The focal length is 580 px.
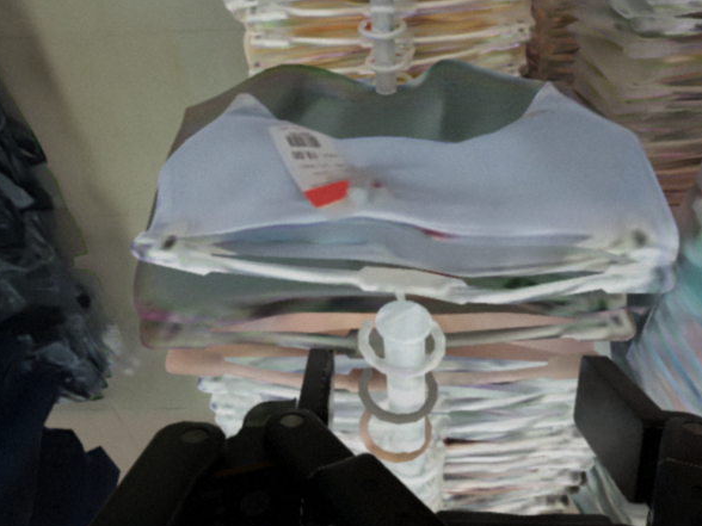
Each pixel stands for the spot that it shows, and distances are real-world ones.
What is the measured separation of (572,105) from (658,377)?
0.294 m

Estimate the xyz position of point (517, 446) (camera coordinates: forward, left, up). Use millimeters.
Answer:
(429, -123, -136)

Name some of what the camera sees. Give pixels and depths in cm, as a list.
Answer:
- lavender garment (431,210): 34.1 cm
- white clothes rack (404,323): 26.2 cm

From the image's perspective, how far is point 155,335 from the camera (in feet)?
1.080

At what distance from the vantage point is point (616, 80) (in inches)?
24.02

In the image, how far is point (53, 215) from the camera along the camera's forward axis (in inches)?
72.10

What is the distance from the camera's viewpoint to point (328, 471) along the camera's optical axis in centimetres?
9.5

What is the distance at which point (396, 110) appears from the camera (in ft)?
1.623

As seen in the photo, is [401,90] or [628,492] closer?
[628,492]

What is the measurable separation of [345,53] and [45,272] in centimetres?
162.7

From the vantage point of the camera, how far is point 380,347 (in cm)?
33.4

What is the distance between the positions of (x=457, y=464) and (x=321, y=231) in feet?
0.743

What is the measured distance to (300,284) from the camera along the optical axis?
368 mm

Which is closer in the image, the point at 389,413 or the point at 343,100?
the point at 389,413

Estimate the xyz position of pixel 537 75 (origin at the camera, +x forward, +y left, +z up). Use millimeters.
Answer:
(973, -312, 313)

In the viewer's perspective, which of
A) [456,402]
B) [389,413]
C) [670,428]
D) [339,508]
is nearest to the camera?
[339,508]

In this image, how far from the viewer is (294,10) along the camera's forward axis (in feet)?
1.757
